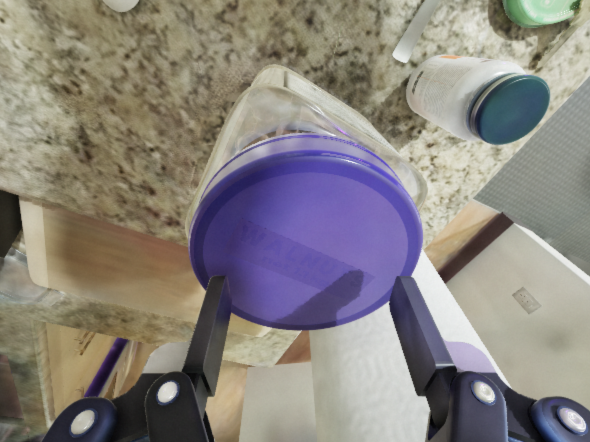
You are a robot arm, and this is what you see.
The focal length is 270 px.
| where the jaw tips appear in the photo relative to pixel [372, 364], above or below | above |
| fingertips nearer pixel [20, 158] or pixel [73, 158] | pixel [73, 158] |
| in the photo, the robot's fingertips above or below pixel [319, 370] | above |
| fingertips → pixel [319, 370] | 119 mm |
